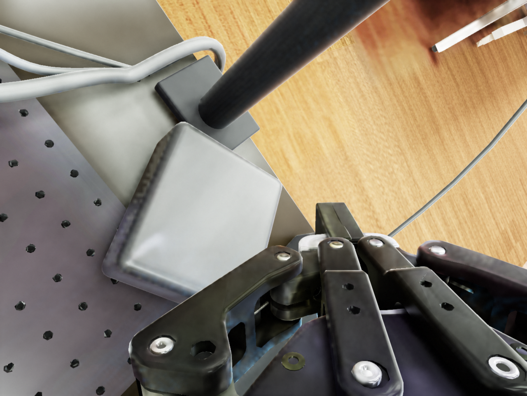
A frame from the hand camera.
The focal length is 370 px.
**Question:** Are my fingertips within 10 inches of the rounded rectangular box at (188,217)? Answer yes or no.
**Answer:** Yes.

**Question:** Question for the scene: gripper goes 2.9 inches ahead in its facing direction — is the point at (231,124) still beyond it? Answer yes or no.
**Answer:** Yes.

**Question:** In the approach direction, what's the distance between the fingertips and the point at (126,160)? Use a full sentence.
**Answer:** The approach depth from the fingertips to the point at (126,160) is about 13.3 centimeters.

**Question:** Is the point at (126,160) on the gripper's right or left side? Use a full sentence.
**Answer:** To bring the tool in line with the point at (126,160), nudge it left.

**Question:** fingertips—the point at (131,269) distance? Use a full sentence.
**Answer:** The distance separating the point at (131,269) from the fingertips is 12.3 centimeters.

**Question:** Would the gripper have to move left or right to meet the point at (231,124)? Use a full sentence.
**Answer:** To center on the point at (231,124), the arm must translate left.

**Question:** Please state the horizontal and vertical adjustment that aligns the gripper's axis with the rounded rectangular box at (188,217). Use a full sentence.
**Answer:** The sideways and vertical offset from the gripper's axis to the rounded rectangular box at (188,217) is 7.9 centimeters to the left and 3.0 centimeters down.

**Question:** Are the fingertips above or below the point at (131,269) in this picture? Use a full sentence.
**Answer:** In the picture, the fingertips are above the point at (131,269).

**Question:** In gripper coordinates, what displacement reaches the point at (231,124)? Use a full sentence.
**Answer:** In the end effector's own frame, reaching the point at (231,124) takes a move of 5.5 centimeters to the left, 1.2 centimeters up and 18.0 centimeters forward.

